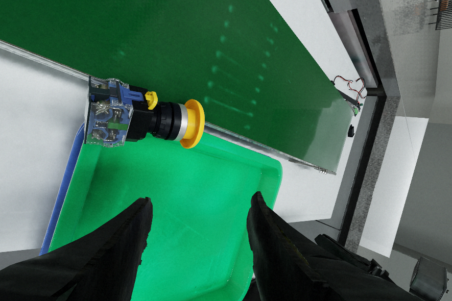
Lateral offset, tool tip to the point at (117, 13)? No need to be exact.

left by 6 centimeters

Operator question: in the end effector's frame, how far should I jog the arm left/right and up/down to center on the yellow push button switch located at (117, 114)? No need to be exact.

left by 5 centimeters, then up by 5 centimeters

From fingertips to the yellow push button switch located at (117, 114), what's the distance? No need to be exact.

7 centimeters

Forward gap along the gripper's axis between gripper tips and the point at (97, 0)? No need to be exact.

6 centimeters

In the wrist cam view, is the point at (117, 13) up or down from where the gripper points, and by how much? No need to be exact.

up by 10 centimeters

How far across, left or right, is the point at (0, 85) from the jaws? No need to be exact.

left by 15 centimeters

